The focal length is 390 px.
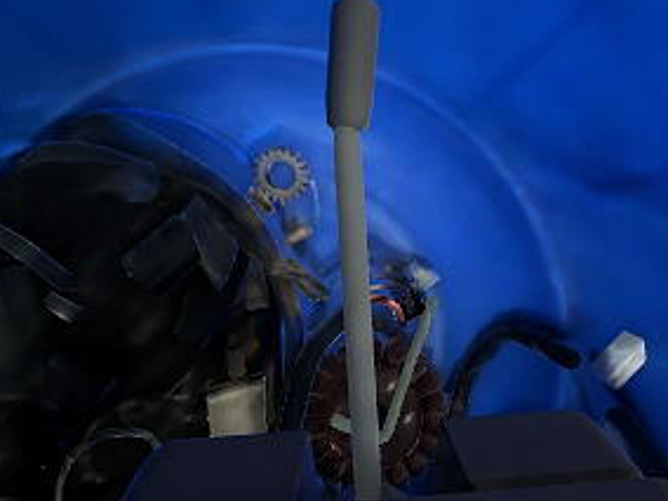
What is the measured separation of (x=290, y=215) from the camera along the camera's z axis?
316 mm

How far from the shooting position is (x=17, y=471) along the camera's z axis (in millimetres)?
175

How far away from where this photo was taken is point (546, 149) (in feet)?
0.67

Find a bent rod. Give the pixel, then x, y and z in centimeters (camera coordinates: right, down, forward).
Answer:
(391, 419), at (4.2, 11.7, 26.1)

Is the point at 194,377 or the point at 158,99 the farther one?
the point at 158,99

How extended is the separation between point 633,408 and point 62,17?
1.128 ft

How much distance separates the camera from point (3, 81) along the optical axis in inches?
7.80

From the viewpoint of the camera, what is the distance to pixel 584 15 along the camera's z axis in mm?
141

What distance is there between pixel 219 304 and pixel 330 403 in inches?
4.77

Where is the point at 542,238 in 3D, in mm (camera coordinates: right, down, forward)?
(138, -7, 244)

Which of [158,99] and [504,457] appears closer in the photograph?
[504,457]

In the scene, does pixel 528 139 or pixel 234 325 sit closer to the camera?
pixel 528 139

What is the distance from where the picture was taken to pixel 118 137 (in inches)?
8.60

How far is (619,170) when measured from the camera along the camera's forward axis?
17.5 centimetres

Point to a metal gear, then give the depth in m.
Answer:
[266,186], 0.303 m

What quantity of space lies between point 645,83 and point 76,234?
0.826ft

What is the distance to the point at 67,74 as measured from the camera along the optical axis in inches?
8.52

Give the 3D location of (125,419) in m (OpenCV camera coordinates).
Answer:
(-0.101, 0.084, 0.198)

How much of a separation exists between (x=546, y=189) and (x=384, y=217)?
0.391ft
